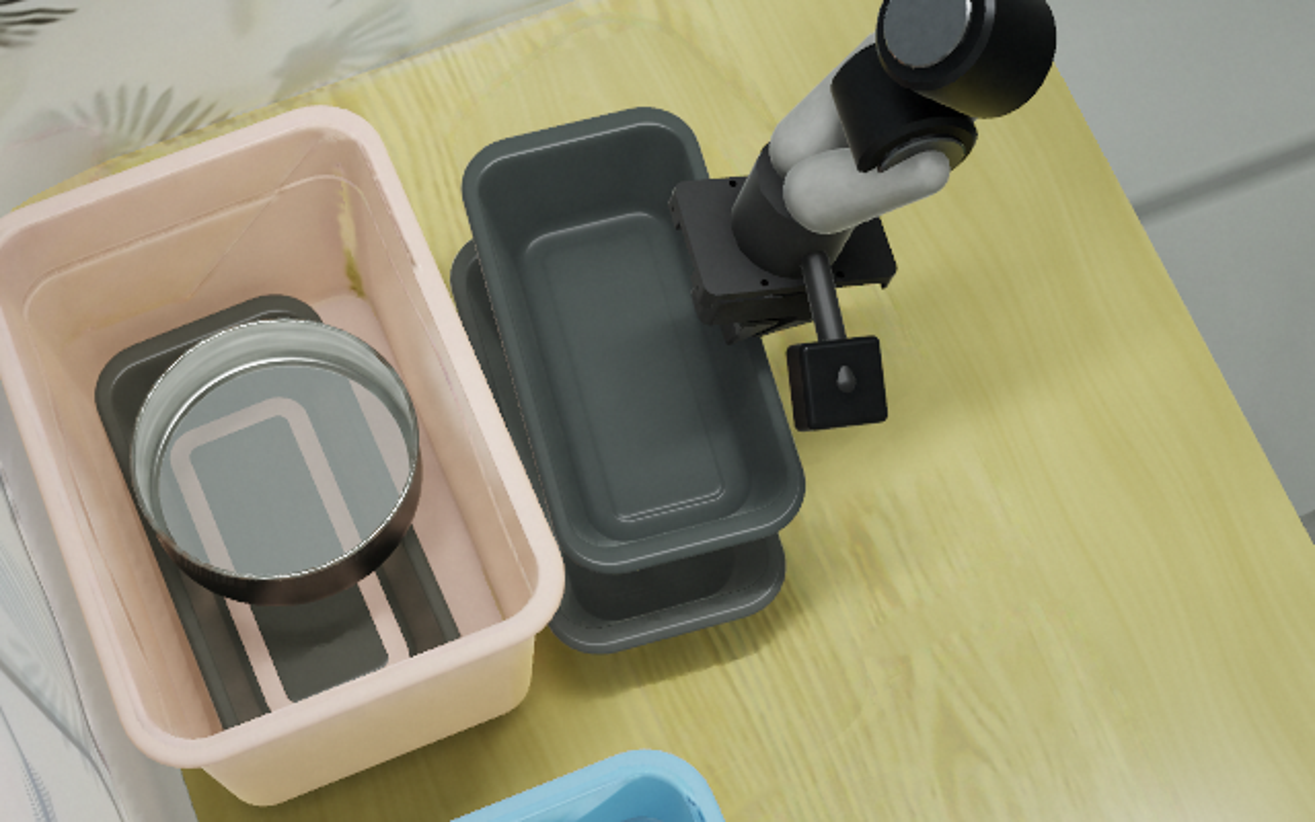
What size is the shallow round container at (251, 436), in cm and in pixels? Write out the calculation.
True size ≈ 15.0 cm
Edges: (151, 526), (410, 396)
Size in pixels = sqrt((410 - 151)^2 + (526 - 396)^2) = 290 px
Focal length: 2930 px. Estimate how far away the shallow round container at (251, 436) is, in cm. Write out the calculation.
Distance from the camera = focal length * true size / size in pixels = 2930 * 15.0 / 290 = 151.6 cm
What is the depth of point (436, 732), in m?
1.50
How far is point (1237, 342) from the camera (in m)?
2.44
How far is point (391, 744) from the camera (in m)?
1.48
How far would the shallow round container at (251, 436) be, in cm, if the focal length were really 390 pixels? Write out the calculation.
Distance from the camera = focal length * true size / size in pixels = 390 * 15.0 / 290 = 20.2 cm
